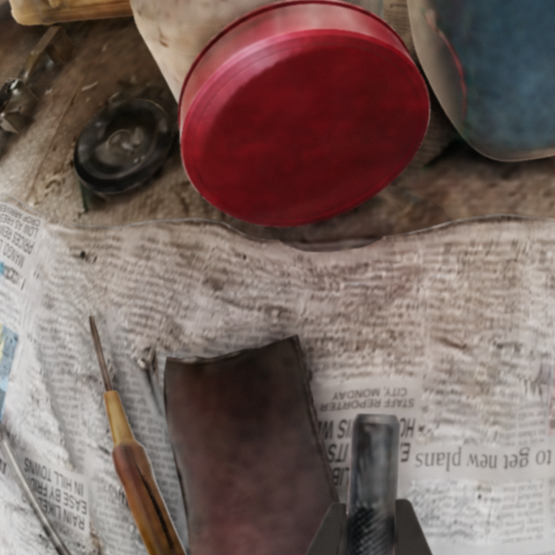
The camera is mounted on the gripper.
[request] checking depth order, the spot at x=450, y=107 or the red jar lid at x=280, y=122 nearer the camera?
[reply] the red jar lid at x=280, y=122
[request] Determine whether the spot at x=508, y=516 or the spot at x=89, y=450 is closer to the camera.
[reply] the spot at x=508, y=516
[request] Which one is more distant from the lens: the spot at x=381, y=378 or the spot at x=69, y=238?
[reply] the spot at x=69, y=238
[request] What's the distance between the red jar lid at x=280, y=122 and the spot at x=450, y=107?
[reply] 0.078 m
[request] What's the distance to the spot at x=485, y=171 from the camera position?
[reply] 0.165 m
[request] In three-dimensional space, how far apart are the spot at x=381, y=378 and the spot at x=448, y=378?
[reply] 0.023 m
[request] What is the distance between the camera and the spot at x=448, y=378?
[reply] 0.146 m
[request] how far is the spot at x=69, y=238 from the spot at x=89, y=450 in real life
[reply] 0.091 m
